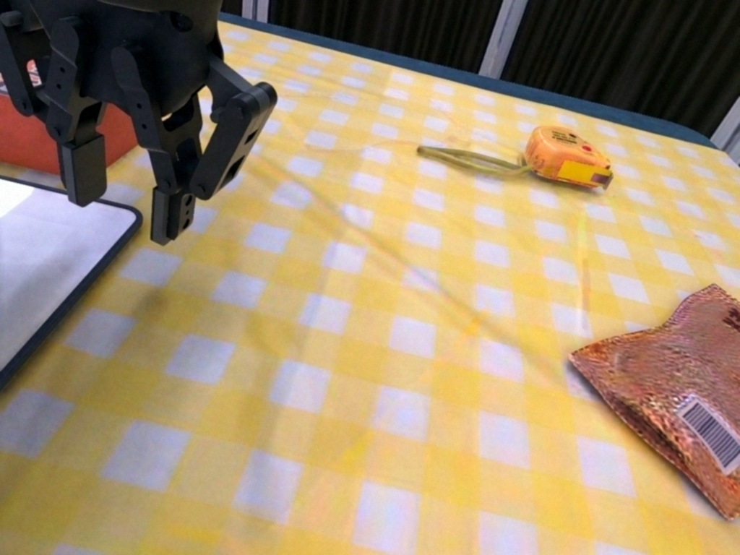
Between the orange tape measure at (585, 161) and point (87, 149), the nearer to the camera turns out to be point (87, 149).
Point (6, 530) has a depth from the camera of 18.6 centimeters.
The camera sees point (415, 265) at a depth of 35.3 centimeters.
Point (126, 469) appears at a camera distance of 21.0 centimeters.
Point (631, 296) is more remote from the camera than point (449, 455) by 13.1 centimeters.
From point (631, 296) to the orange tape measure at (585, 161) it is 16.1 centimeters.
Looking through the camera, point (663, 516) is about 24.4 centimeters away.
